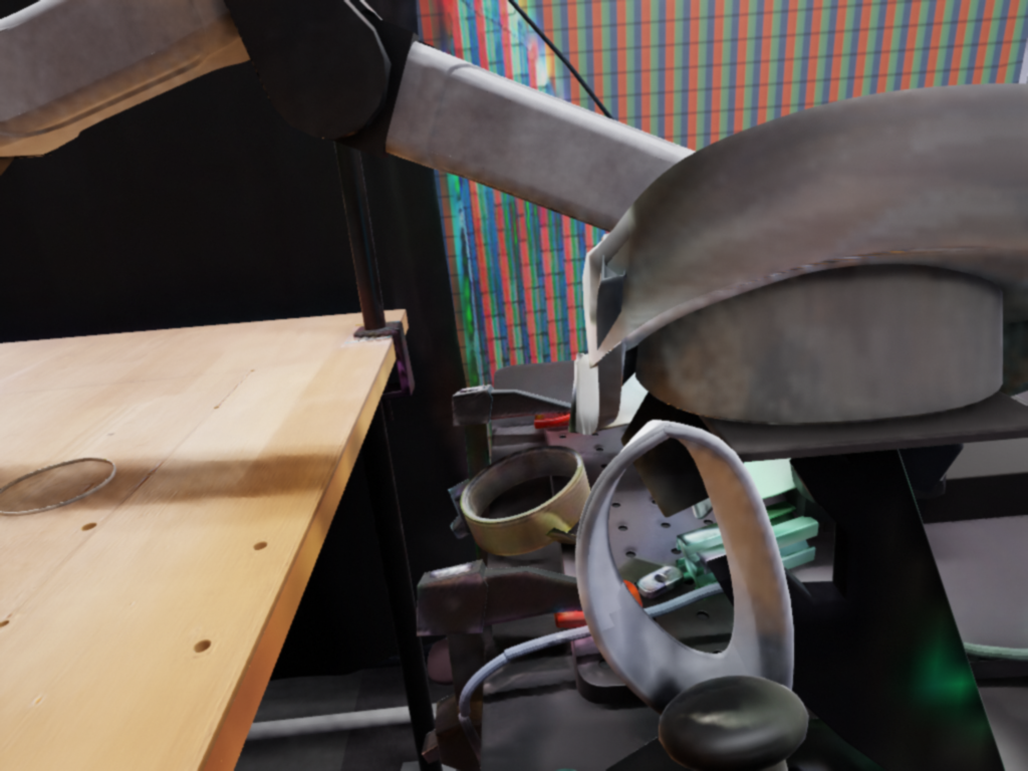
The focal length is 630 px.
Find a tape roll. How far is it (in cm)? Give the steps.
Position in the image: (547, 523)
Edges: (463, 512), (590, 488)
Span in the image = √((590 − 463)² + (512 − 488)²) = 129 px
Actual span ≈ 8.0 cm
Depth = focal length × actual span ÷ span in the image = 630 × 8.0 ÷ 129 = 39.1 cm
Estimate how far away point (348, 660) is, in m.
1.161
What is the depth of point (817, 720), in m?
0.258
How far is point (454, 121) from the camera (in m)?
0.330
